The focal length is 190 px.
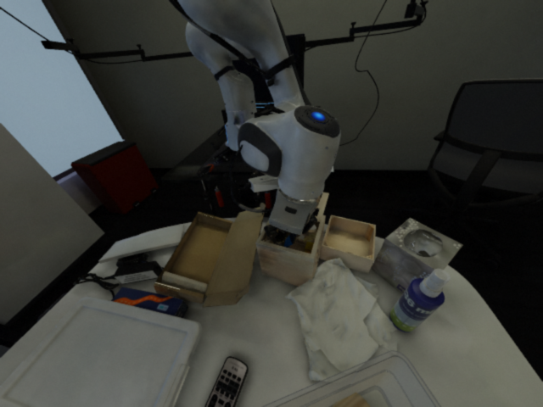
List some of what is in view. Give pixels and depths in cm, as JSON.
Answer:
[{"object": "chair", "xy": [488, 161], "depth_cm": 92.2}, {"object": "open brown cardboard box", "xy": [204, 245], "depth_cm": 61.7}, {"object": "grey tissue box", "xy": [406, 249], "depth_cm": 41.9}, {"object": "crumpled white paper", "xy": [334, 294], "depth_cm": 46.7}, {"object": "small wooden tray", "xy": [338, 244], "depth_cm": 59.9}]

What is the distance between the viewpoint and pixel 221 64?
582 mm

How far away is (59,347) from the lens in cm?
40.0

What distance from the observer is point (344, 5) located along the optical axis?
1379mm

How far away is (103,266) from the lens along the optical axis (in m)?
0.615

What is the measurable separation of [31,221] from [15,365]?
1.466 m

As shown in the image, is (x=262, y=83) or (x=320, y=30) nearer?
(x=262, y=83)

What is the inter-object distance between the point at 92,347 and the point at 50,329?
200 millimetres

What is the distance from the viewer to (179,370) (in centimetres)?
35.3

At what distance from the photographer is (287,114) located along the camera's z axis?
0.286 m

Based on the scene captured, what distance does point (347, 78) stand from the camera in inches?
64.79

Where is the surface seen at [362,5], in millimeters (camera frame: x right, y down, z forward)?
(648, -1407, 1364)

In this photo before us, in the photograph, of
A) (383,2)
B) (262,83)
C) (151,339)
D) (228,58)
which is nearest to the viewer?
(151,339)

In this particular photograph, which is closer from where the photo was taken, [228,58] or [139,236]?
[228,58]

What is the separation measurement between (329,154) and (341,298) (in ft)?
1.173

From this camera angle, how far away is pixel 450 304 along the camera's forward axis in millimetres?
446

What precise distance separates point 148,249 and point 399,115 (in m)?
2.154

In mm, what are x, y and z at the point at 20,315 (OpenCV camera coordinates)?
(-1676, 752, 1284)
